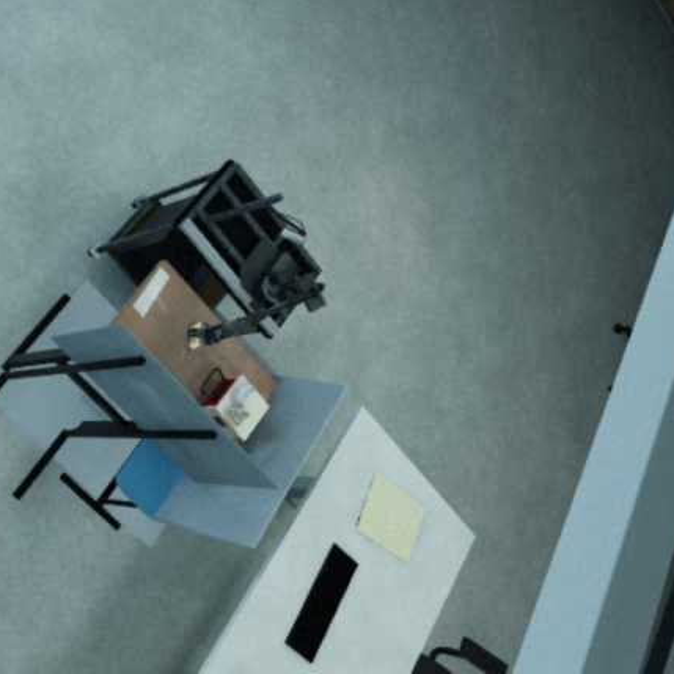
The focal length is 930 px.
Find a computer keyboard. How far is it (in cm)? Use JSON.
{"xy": [329, 582], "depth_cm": 303.1}
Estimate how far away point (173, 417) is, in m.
2.684
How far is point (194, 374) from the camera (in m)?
2.905
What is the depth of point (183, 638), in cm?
353.2
